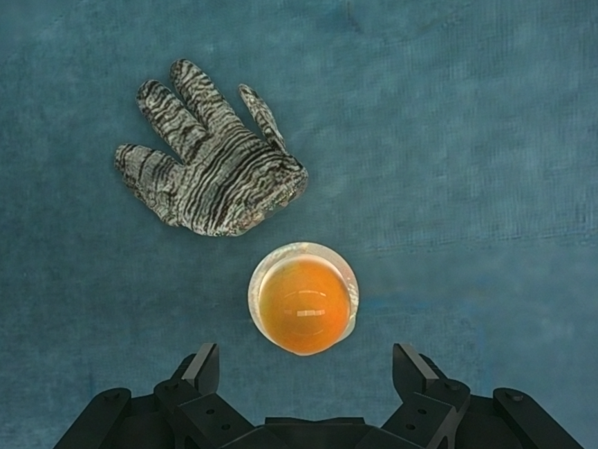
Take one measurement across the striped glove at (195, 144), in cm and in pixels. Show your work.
Physical span ~ 13.7 cm
Edges: (150, 79), (252, 226)
Span in pixels = sqrt((252 - 150)**2 + (226 - 79)**2) = 179 px
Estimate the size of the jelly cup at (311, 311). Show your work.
Physical span ~ 8.7 cm
Edges: (276, 249), (331, 345)
Span in pixels = sqrt((331 - 276)**2 + (345 - 249)**2) = 111 px
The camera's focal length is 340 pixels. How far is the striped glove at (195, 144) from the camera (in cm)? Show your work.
Distance from the camera = focal length * physical span / span in pixels = 340 * 13.7 / 179 = 26.0 cm
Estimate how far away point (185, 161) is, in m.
0.261
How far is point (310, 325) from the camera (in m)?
0.224
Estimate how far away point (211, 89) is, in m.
0.264
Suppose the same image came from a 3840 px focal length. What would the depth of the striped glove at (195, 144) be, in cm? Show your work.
Distance from the camera = focal length * physical span / span in pixels = 3840 * 13.7 / 179 = 293.9 cm
